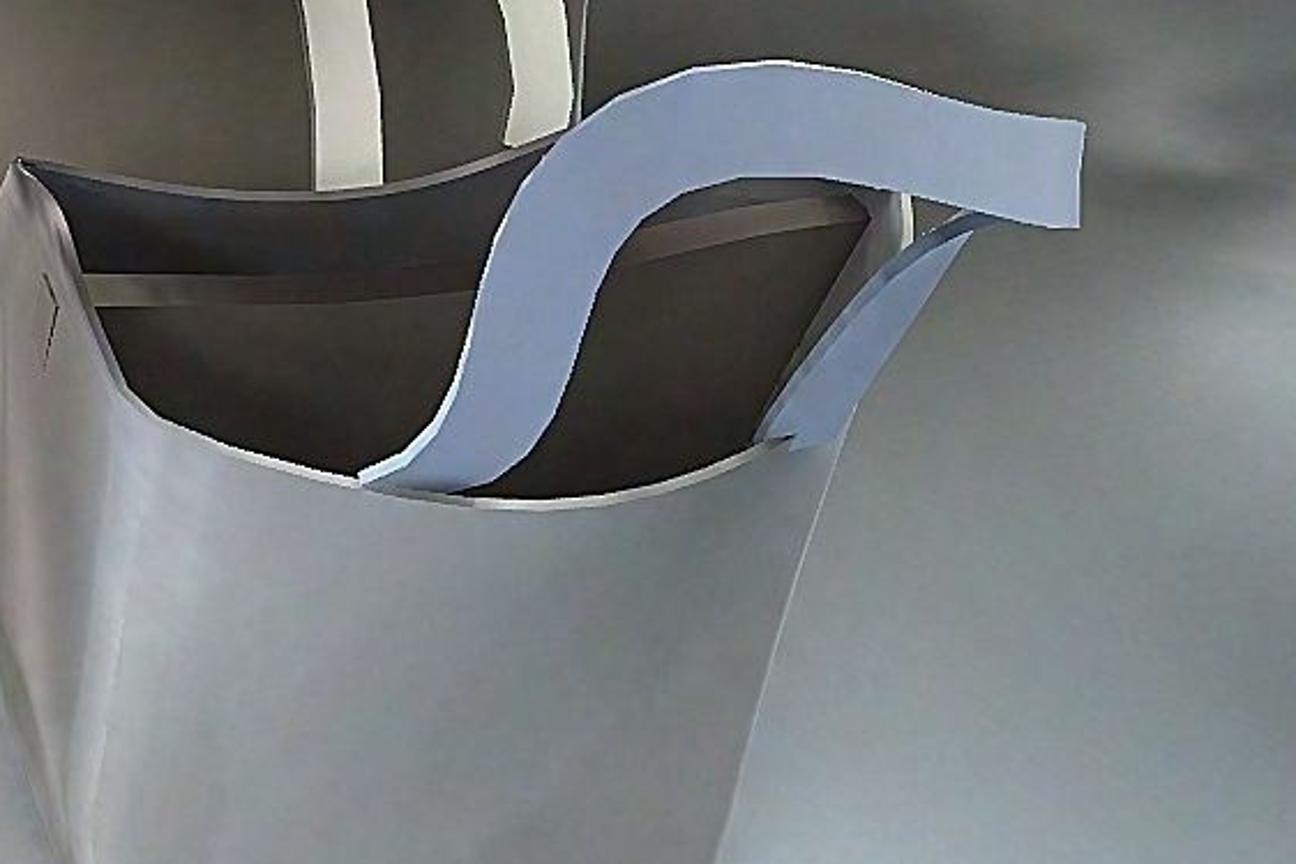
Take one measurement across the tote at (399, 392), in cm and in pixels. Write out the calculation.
True size ≈ 23.2 cm
Edges: (7, 173), (787, 610)
Size in pixels = √((787 − 7)² + (610 − 173)²) = 894 px
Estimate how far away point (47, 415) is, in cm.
50.9
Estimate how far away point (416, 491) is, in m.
0.452
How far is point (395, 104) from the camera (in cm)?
63.8
